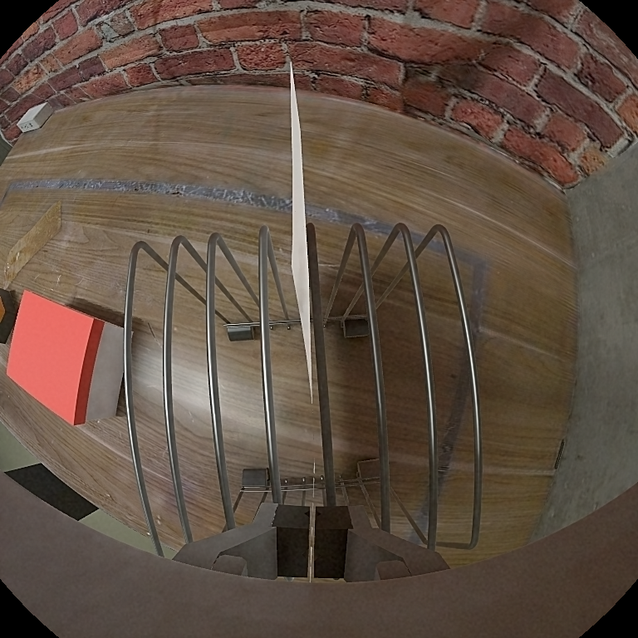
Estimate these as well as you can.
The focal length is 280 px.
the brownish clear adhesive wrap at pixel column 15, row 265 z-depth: 12.1 inches.
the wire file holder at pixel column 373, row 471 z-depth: 10.5 inches.
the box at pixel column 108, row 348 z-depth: 10.0 inches.
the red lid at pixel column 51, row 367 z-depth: 8.2 inches.
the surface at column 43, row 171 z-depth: 13.8 inches.
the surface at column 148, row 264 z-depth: 12.5 inches.
